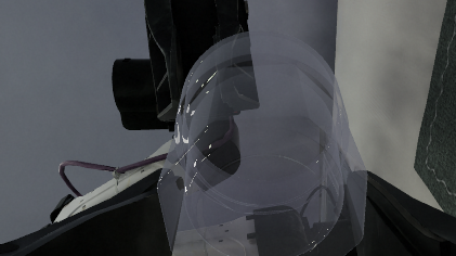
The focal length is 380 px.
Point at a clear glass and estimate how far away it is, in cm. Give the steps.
Location: (245, 162)
Opposite edges: (163, 166), (359, 152)
Size in pixels = sqrt((359 - 163)^2 + (166 - 152)^2) = 196 px
Physical size ≈ 5.7 cm
Distance = focal length * physical size / size in pixels = 380 * 5.7 / 196 = 11.1 cm
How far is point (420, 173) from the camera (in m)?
0.355
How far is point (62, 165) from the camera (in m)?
0.518
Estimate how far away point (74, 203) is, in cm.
46.5
